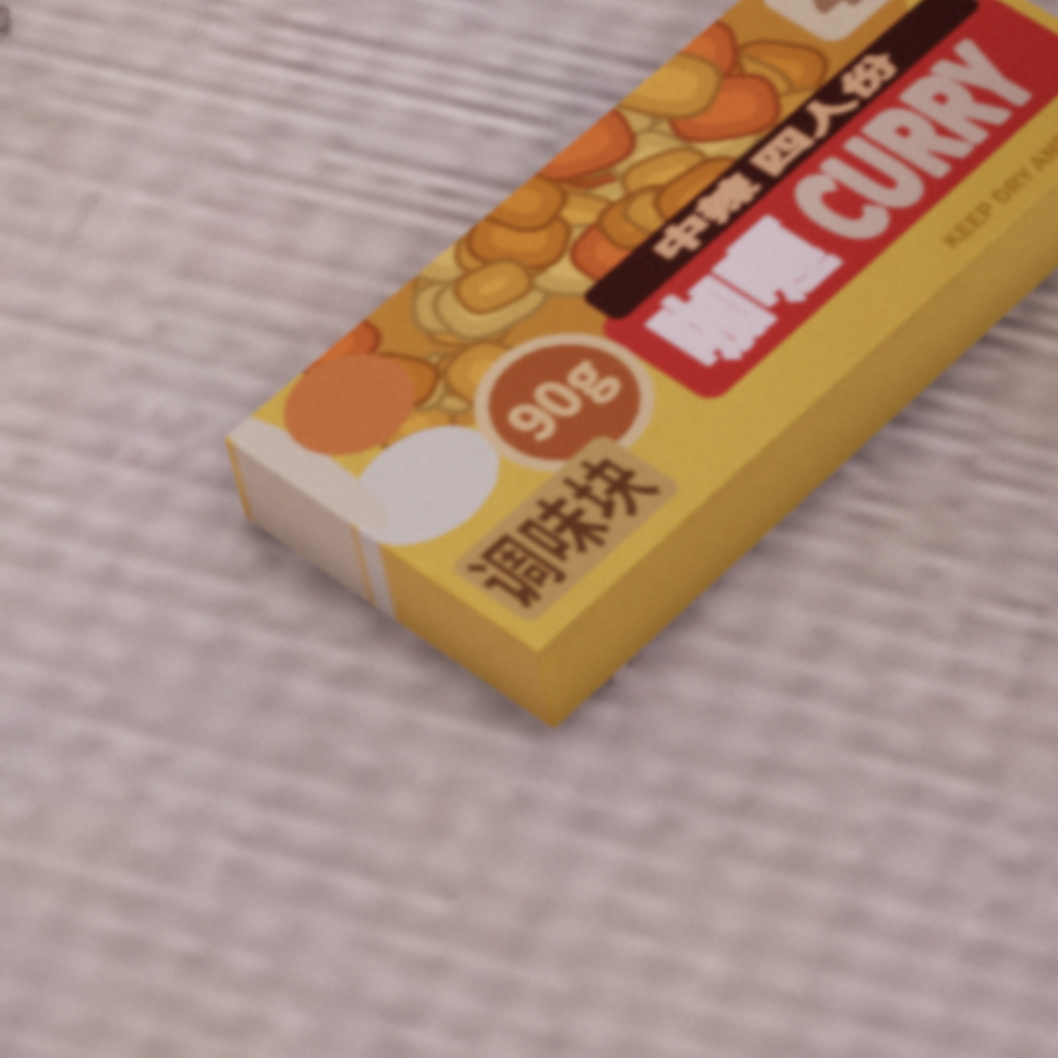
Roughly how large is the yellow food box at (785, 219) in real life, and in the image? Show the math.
Real size ≈ 15.1 cm
Edge pixels: (368, 602), (1025, 0)
Apparent size = sqrt((1025 - 368)^2 + (602 - 0)^2) = 891 px
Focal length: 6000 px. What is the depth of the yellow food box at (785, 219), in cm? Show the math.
Distance = focal length * real size / apparent size = 6000 * 15.1 / 891 = 101.7 cm
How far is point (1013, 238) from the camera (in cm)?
96.8
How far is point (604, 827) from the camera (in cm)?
91.3
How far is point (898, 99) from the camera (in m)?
0.984
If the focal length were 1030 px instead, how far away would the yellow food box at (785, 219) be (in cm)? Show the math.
Distance = focal length * real size / apparent size = 1030 * 15.1 / 891 = 17.5 cm
